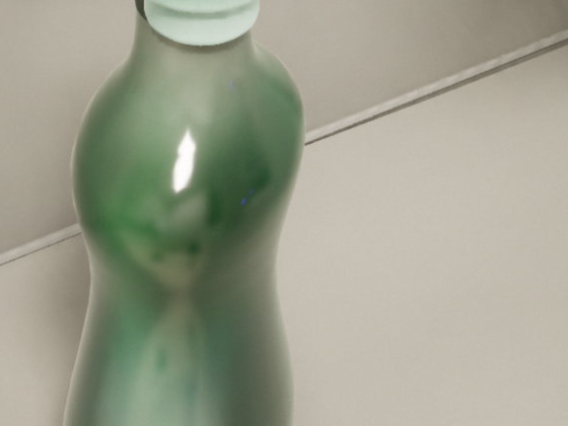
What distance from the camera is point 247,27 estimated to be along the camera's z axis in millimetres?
390

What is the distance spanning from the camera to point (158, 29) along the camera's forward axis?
389 millimetres

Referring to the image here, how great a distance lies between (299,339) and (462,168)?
8.5 cm

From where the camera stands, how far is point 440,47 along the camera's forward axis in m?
0.62

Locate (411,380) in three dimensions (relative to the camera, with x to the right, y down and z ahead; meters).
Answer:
(0.033, 0.043, 0.536)

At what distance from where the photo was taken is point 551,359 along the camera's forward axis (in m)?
0.54

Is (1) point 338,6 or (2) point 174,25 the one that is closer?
(2) point 174,25

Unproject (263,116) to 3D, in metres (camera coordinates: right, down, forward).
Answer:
(-0.004, -0.019, 0.408)

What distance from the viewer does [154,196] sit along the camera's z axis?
397 millimetres

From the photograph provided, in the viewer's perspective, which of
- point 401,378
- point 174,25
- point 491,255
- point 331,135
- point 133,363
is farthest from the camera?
point 331,135

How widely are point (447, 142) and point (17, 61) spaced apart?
5.55 inches

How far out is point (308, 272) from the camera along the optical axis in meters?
0.57

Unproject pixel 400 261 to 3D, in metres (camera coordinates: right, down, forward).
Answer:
(0.032, 0.013, 0.569)

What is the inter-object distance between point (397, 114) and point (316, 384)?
11.3 cm

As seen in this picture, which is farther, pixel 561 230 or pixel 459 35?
pixel 459 35

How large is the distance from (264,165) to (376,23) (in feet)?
0.65

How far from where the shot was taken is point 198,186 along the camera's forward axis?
1.306ft

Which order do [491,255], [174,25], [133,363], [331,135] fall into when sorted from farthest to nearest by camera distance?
[331,135] → [491,255] → [133,363] → [174,25]

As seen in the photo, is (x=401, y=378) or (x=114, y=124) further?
(x=401, y=378)

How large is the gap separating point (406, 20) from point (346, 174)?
4.9 cm

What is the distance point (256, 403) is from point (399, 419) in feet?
0.27

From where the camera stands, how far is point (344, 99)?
60.8 centimetres

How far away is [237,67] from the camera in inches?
15.77
